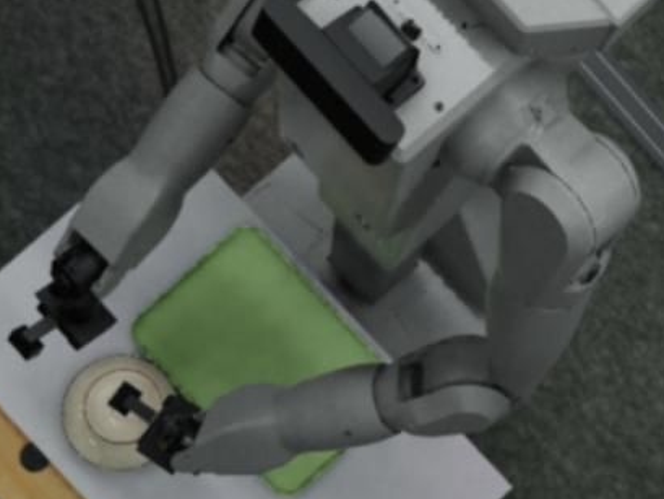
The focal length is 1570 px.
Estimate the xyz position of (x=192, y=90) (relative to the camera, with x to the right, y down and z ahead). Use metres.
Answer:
(-0.179, -0.206, 2.074)

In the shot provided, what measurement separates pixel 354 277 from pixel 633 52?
882mm

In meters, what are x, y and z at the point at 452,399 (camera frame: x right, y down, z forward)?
(0.148, 0.184, 1.924)

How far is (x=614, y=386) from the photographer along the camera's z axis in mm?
3124

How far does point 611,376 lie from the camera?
3.127 meters

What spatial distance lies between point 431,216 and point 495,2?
63.3 centimetres

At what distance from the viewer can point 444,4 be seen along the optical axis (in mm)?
1528

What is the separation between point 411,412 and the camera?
6.435 feet

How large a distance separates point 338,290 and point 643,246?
27.20 inches

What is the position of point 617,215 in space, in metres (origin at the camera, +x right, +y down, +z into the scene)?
(0.292, -0.035, 1.586)

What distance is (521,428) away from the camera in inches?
122.20

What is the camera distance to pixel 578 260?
62.86 inches

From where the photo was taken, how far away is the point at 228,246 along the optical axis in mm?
2534

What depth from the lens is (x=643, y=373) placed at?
123.23 inches

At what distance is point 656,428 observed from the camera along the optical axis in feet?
10.203
